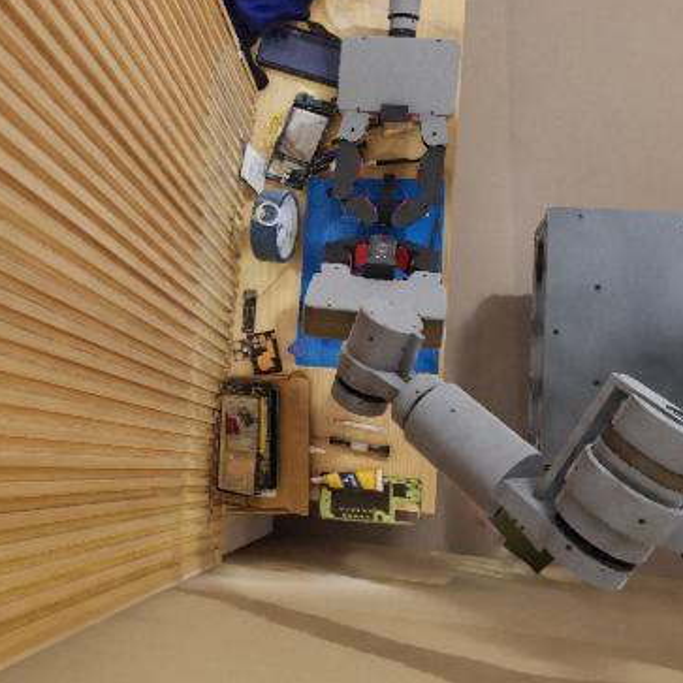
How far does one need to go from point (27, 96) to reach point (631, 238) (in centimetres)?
134.0

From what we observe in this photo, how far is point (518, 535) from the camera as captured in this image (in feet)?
5.07

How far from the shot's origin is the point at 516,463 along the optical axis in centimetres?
71.4

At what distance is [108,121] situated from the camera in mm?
747

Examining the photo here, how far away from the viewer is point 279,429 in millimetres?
1269

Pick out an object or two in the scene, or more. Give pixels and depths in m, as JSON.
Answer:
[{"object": "blue alarm clock", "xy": [273, 236], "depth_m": 1.233}, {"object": "dark phone case", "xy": [277, 47], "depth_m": 1.402}, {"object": "brown cardboard box", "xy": [294, 407], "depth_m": 1.277}, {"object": "opened phone", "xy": [311, 121], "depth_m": 1.372}]

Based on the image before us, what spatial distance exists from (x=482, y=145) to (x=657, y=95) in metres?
0.45

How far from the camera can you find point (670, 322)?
5.355 ft

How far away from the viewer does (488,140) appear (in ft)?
7.00

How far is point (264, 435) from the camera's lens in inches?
49.51

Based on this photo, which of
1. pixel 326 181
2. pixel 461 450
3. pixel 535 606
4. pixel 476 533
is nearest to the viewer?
pixel 461 450

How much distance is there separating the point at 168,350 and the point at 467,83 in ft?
4.80

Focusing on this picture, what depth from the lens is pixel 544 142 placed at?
2122mm

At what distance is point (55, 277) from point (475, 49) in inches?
69.72

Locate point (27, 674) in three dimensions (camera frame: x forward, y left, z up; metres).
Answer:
(0.617, 0.240, -0.253)

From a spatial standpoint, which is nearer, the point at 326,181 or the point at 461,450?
the point at 461,450

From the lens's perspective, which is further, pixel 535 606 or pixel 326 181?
pixel 326 181

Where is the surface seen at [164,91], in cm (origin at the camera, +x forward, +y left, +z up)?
(90.0, 20.2, 28.5)
